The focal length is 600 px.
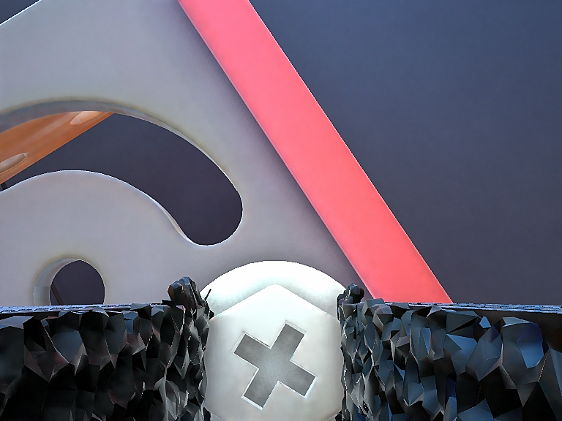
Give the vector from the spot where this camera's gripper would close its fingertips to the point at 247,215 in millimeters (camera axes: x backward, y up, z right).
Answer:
(-38, 19, -6)

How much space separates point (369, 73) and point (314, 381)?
22.9 cm

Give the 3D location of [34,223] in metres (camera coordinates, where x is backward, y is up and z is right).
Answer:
(-0.131, -0.003, -0.054)

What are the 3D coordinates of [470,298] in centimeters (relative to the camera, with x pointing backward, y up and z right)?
(-27.8, -4.1, 8.9)

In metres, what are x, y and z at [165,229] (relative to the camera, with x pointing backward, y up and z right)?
(-0.130, -0.004, -0.025)

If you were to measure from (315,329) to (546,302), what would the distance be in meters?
0.226

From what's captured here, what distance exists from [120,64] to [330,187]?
2.18 inches

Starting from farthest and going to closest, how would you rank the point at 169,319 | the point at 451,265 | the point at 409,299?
the point at 451,265 > the point at 409,299 > the point at 169,319

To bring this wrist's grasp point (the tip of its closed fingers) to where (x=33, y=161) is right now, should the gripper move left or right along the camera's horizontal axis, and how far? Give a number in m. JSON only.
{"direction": "left", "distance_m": 0.092}

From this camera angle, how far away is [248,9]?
0.129 meters

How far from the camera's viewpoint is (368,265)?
0.122 metres

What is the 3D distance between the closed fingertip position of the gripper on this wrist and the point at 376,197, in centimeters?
4.4

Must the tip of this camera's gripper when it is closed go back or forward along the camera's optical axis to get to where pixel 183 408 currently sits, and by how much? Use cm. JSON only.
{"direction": "back", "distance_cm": 2.3}

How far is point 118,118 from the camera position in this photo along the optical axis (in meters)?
0.293

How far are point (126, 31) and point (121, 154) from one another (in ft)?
0.533

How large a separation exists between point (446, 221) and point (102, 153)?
0.170 m

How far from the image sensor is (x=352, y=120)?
0.952 ft

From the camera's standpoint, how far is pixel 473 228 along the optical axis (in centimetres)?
28.2

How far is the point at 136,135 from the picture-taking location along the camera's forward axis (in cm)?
29.2

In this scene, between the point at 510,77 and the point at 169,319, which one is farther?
the point at 510,77

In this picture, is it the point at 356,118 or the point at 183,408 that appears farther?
the point at 356,118

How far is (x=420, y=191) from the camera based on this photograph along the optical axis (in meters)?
0.285

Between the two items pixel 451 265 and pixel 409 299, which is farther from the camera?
pixel 451 265

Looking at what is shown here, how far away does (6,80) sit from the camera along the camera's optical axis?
0.134 metres

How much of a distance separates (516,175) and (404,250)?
18.7 cm

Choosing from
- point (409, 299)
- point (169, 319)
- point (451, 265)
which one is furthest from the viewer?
point (451, 265)

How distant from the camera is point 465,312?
37 mm
